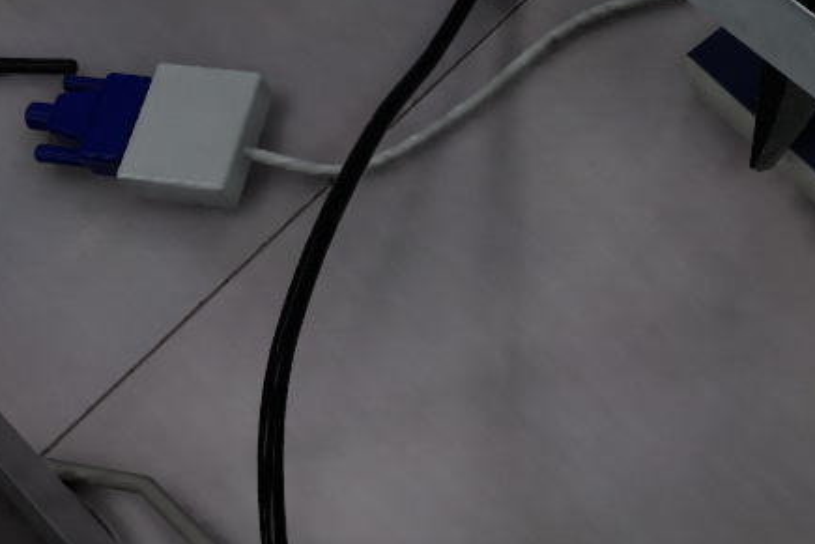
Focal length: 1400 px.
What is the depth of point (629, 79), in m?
0.472
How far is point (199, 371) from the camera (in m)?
0.444
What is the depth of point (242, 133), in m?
0.465
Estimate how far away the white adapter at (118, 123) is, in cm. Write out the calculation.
Actual size ≈ 8.4 cm
Endpoints: (24, 112), (257, 141)
Size in pixels = √((257 − 24)² + (141 − 112)²) = 235 px
Distance = focal length × actual size / size in pixels = 1400 × 8.4 / 235 = 50.0 cm
